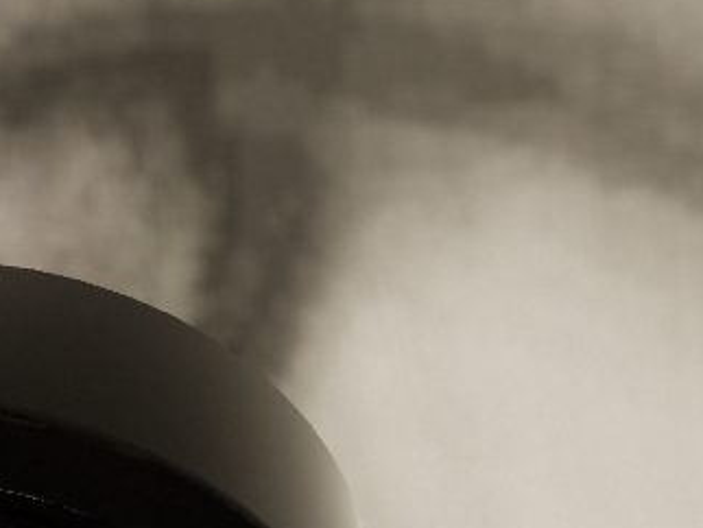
Operator: Distance, the surface at (437, 389) to the surface at (311, 121)?
Robot: 3.8cm
Operator: Measure the straight-line distance from the surface at (359, 236) to the surface at (514, 378).
Robot: 2.7cm
Operator: Camera distance of the surface at (62, 439)?
Robot: 8.1cm
Operator: Relative to the camera, is the surface at (12, 42) nearer than the surface at (437, 389)? True or false?
Robot: True
Operator: At what distance from the camera does the surface at (359, 236) appear?
Robot: 13.2cm
Operator: In the actual world, the surface at (12, 42) is how far from the surface at (108, 417)?
Robot: 5.1cm
Operator: What's the range from the camera to the surface at (514, 378)?
Robot: 14.2cm
